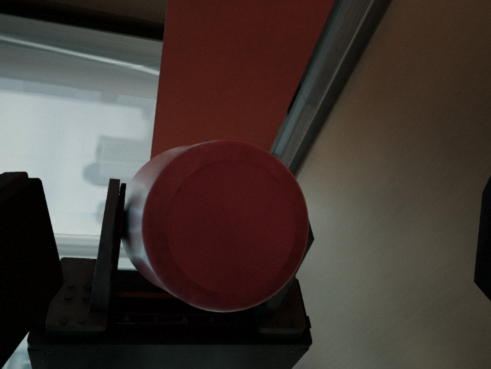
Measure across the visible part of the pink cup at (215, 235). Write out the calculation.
Physical span: about 5.5 cm
Endpoints: (215, 140), (215, 311)
Span in pixels = 311 - 140 = 171 px
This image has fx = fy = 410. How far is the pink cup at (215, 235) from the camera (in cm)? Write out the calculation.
Depth = focal length * physical span / span in pixels = 410 * 5.5 / 171 = 13.2 cm
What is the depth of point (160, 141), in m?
1.027
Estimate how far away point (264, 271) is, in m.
0.131
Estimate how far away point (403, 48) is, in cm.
67.3
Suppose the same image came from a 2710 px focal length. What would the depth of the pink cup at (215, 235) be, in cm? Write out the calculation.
Depth = focal length * physical span / span in pixels = 2710 * 5.5 / 171 = 87.2 cm
